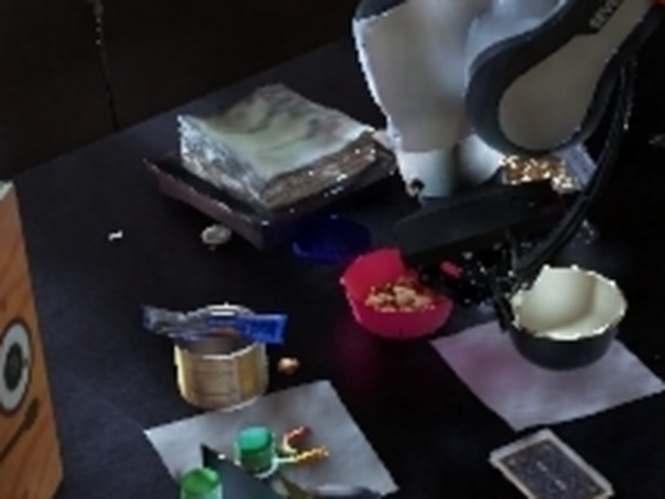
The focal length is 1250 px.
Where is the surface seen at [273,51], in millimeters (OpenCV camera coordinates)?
(-122, -407, 2573)

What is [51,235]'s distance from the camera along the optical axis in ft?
4.74

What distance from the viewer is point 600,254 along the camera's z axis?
136.2cm

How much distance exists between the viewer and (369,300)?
127.5 centimetres

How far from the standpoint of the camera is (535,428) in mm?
1123

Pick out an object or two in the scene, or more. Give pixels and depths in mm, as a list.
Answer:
- bowl (563, 300): 1210 mm

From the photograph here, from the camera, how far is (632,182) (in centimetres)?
149.3

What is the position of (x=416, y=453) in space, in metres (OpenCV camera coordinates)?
(0.074, 0.180, 1.101)

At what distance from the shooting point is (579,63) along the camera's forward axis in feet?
2.88

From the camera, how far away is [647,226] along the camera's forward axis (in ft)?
4.62

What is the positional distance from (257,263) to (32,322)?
41.0 centimetres

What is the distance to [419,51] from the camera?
0.96 meters

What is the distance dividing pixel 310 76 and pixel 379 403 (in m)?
0.74
